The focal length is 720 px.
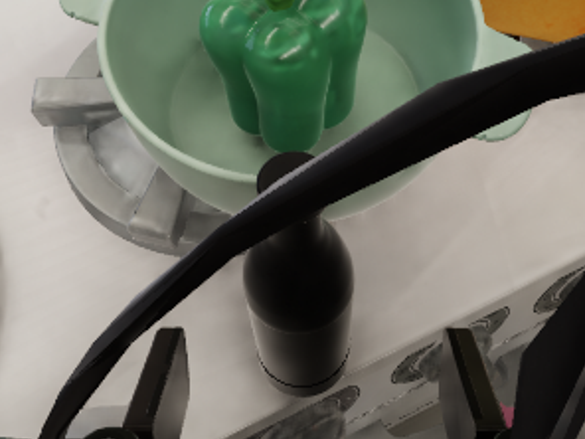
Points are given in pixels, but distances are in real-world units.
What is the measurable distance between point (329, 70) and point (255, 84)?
0.88 inches

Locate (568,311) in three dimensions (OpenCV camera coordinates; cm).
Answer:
(1.7, 0.6, 4.4)

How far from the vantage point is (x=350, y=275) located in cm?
19.4

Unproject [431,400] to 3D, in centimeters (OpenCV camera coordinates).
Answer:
(7.5, 9.7, 37.6)

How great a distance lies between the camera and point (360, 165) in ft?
0.215

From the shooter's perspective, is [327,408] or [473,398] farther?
[327,408]

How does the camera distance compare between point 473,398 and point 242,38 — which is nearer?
point 473,398

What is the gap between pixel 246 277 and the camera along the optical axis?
0.193 m

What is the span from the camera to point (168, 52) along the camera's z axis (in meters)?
0.269

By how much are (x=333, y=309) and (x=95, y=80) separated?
156mm

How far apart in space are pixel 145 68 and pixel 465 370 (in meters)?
0.162

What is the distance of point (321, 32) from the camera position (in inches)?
8.36

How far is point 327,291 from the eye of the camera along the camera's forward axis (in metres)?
0.186

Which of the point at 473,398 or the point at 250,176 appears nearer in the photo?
the point at 473,398

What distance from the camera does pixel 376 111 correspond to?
261 millimetres

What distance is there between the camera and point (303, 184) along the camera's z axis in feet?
0.230

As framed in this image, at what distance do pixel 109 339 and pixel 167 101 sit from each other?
0.187 meters
